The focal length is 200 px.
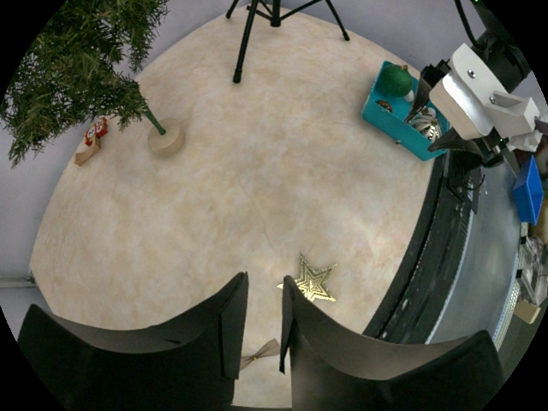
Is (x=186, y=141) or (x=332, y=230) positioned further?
(x=186, y=141)

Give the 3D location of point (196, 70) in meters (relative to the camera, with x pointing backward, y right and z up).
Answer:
(-0.351, -0.171, 0.297)

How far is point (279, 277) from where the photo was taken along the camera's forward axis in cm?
26.8

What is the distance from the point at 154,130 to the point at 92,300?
13.34 inches

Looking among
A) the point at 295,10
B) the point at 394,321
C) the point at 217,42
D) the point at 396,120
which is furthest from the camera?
the point at 217,42

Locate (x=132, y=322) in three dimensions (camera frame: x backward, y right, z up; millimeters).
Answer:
(-237, -238, -196)

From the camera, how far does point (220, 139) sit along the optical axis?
0.312 metres

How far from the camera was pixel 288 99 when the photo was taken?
0.335 metres

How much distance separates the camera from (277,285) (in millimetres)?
260

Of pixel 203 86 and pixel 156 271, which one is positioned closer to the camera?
pixel 156 271

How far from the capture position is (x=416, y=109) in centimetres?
16.6

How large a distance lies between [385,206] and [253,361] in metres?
0.322

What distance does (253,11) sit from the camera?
23.7 cm

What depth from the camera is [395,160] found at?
31.8 cm

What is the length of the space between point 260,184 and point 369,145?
20.7 cm

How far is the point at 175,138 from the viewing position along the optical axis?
0.277m

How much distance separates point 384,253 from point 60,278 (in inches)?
25.56
